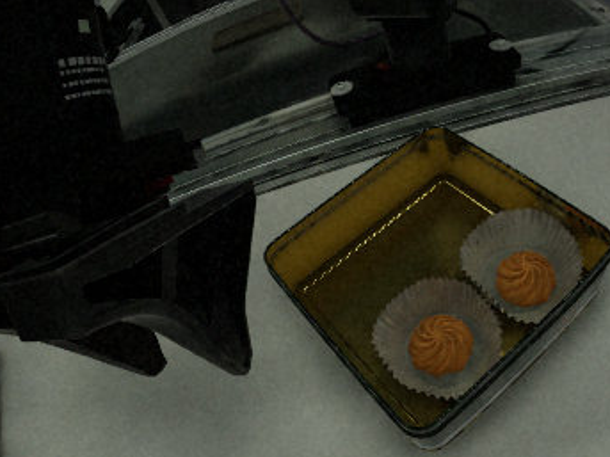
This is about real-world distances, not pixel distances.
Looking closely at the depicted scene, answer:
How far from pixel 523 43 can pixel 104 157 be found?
0.506m

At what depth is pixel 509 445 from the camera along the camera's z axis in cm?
23.0

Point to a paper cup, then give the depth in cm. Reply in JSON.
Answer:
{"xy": [409, 306], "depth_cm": 29.1}

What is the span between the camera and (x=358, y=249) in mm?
359

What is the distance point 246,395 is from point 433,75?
33.4cm

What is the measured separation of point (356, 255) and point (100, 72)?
0.263m

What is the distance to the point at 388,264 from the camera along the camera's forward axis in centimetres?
34.1

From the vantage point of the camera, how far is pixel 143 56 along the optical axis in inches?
33.34

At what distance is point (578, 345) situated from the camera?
0.249 metres

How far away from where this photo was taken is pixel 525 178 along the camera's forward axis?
281 millimetres

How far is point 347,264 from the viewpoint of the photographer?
1.162 ft

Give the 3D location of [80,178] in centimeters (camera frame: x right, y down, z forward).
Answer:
(-5.4, -1.2, 10.0)

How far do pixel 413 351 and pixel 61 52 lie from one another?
250mm

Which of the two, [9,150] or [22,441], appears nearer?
[9,150]

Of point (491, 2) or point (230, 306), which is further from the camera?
point (491, 2)

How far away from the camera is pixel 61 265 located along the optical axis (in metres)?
0.081

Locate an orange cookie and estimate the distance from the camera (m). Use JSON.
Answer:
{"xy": [525, 280], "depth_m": 0.269}

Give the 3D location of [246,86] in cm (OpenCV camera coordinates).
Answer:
(-8.2, -19.1, 59.4)

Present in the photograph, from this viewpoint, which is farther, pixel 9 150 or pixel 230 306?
pixel 230 306
